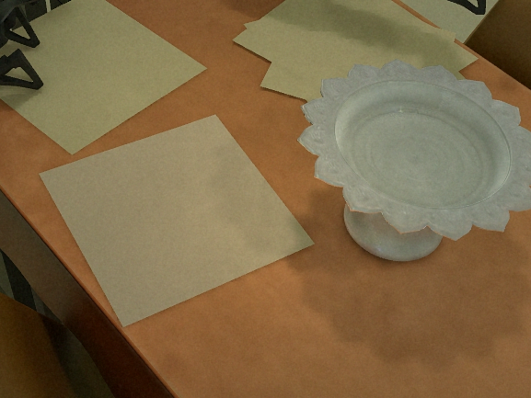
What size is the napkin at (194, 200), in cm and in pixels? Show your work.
True size ~ 27.7 cm
Edges: (81, 250), (259, 172)
Size in the image = sqrt((259 - 81)**2 + (250 - 172)**2) = 194 px
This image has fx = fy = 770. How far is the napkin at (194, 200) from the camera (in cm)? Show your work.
Distance from the camera = focal length * true size / size in the image = 770 * 27.7 / 194 = 109.9 cm
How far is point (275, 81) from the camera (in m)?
1.237
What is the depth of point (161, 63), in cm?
124.0
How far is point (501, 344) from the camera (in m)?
0.969
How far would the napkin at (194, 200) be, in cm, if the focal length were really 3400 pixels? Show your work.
Distance from the camera = focal length * true size / size in the image = 3400 * 27.7 / 194 = 485.5 cm
